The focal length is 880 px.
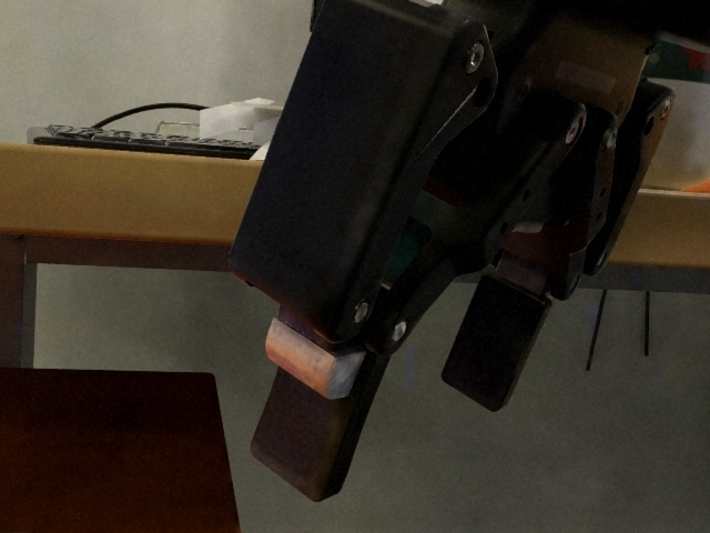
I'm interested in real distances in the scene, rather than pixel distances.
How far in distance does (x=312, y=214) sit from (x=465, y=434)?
3.501 feet

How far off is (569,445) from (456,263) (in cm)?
109.9

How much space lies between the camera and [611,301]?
3.952 feet

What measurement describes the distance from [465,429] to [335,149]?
1069 millimetres

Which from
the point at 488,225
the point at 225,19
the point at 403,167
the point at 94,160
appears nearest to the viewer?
the point at 403,167

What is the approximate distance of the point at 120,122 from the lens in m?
1.058

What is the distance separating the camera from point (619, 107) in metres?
0.223

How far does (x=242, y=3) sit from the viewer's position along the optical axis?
107.3 cm

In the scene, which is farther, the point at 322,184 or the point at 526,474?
the point at 526,474

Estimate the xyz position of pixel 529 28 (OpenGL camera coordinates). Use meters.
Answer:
(0.033, 0.045, -0.165)

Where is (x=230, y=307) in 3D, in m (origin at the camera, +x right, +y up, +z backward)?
(-0.157, -0.051, -1.103)

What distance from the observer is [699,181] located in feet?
1.281

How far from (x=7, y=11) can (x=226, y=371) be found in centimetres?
50.2

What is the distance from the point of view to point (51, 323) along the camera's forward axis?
106.3 centimetres

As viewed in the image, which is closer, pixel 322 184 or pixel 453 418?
pixel 322 184

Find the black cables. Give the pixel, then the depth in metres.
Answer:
(103, 123), 0.918 metres

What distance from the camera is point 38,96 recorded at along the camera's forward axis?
3.402ft

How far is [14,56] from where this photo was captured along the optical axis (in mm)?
1028
